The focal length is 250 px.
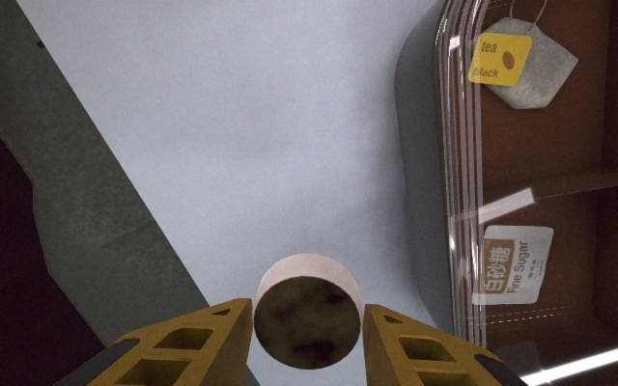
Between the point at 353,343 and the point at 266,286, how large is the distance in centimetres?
3.2

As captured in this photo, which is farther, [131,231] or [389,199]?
[131,231]

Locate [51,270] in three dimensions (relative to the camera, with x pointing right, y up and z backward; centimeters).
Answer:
(-93.3, -28.2, -90.1)

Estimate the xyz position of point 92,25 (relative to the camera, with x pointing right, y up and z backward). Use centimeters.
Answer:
(-14.8, 11.4, -17.0)

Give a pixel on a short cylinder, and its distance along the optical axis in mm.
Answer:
(304, 306), 75 mm

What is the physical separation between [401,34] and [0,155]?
117.4 cm

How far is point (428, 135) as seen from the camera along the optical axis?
4.96 inches

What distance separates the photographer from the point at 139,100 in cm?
18.0

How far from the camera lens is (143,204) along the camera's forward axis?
0.828 metres

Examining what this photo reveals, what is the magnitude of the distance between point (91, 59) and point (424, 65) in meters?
0.218

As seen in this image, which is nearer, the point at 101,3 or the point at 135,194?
the point at 101,3

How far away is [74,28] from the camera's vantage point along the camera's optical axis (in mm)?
170

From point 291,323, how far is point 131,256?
102.7 cm

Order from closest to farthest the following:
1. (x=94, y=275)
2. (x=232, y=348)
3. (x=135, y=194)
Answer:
1. (x=232, y=348)
2. (x=135, y=194)
3. (x=94, y=275)

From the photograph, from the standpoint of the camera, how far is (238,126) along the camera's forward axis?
18.2 centimetres

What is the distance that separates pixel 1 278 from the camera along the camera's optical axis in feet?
2.487

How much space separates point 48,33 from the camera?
0.172 m

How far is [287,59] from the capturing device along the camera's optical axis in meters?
0.170
